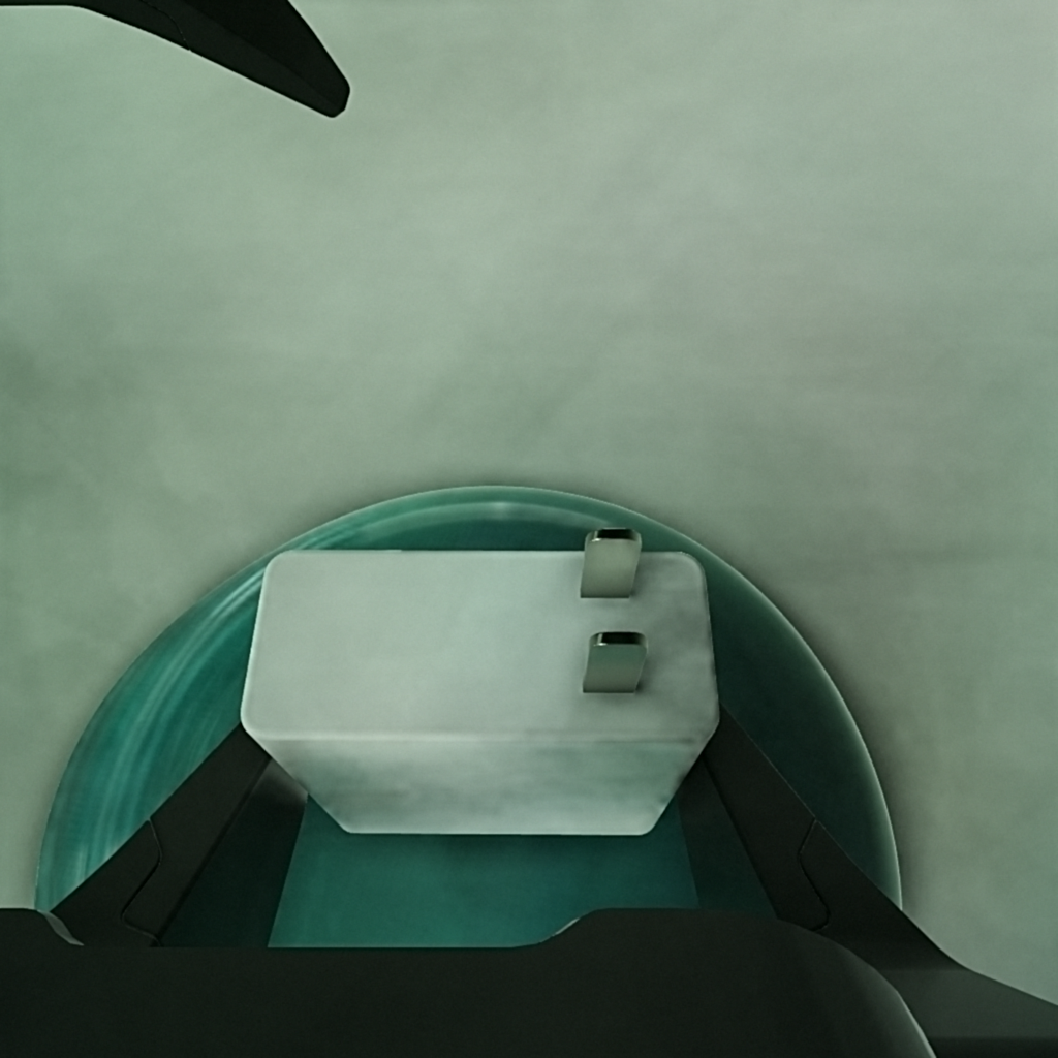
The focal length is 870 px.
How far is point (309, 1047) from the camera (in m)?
0.03
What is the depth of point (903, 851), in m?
0.19
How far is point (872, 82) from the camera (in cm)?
32.6
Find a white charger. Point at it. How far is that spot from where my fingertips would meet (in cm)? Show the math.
Where the fingertips would meet: at (481, 696), depth ≈ 14.4 cm
White charger: at (483, 723), depth ≈ 10.4 cm
Forward = object depth − fingertip depth = 10.4 − 14.4 = -4.0 cm
Right of the fingertips ≈ 0.2 cm
Down from the fingertips ≈ -0.4 cm
Total distance = √(forward² + right² + down²) = √((-4.0)² + 0.2² + (-0.4)²) = 4.0 cm
